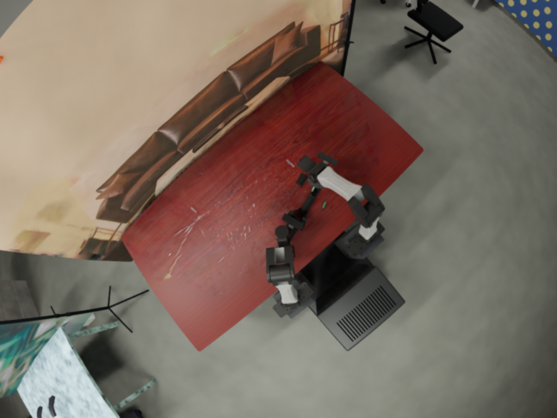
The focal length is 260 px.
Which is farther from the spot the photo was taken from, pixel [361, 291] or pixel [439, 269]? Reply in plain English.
Ranking pixel [361, 291] and pixel [439, 269] by depth, the farther comes out as pixel [439, 269].
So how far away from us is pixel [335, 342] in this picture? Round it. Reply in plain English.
The depth of pixel [335, 342] is 1.8 metres.
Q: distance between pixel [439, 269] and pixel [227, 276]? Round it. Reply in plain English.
A string stretched from pixel [439, 269] to pixel [227, 276] would measure 1.6 metres.
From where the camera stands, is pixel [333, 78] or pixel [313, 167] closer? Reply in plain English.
In the depth comparison of pixel [333, 78] and pixel [313, 167], the closer one is pixel [313, 167].
